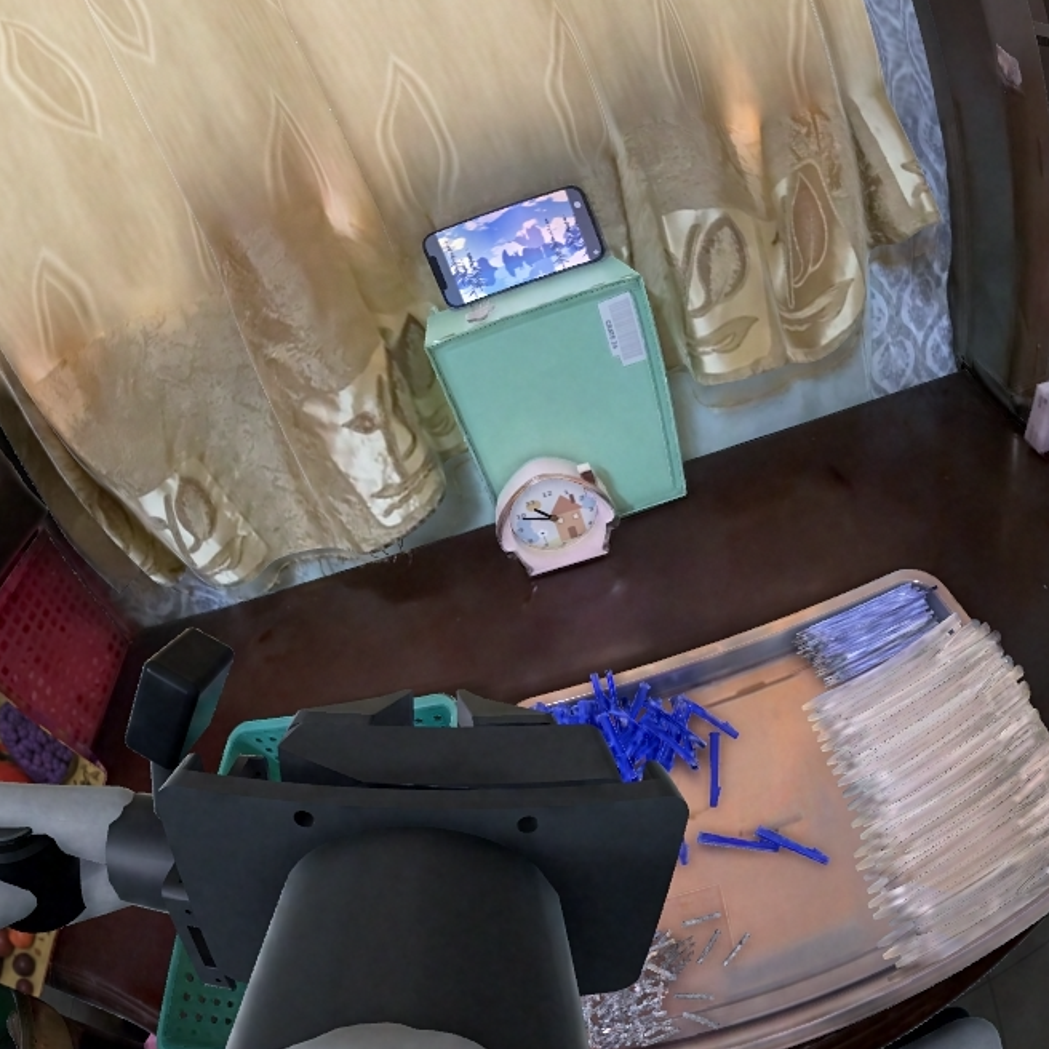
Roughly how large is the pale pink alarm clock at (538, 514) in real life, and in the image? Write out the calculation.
Actual size ≈ 11.0 cm
Edge pixels: (495, 528), (607, 494)
Size in pixels = √((607 − 495)² + (528 − 494)²) = 117 px
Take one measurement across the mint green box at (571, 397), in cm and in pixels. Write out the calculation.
Actual size ≈ 19.9 cm
Edge pixels: (461, 431), (663, 370)
Size in pixels = √((663 − 461)² + (431 − 370)²) = 211 px
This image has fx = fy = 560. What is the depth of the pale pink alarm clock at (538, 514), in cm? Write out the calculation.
Distance = focal length × actual size ÷ size in pixels = 560 × 11.0 ÷ 117 = 52.6 cm
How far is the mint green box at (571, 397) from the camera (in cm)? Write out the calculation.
Distance = focal length × actual size ÷ size in pixels = 560 × 19.9 ÷ 211 = 52.8 cm
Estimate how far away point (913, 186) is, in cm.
34.4
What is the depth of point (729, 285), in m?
0.436
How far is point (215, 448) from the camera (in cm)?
58.4
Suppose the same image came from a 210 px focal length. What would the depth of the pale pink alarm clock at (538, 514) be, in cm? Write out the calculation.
Distance = focal length × actual size ÷ size in pixels = 210 × 11.0 ÷ 117 = 19.7 cm
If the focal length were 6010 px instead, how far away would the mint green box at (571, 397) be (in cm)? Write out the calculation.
Distance = focal length × actual size ÷ size in pixels = 6010 × 19.9 ÷ 211 = 566.8 cm
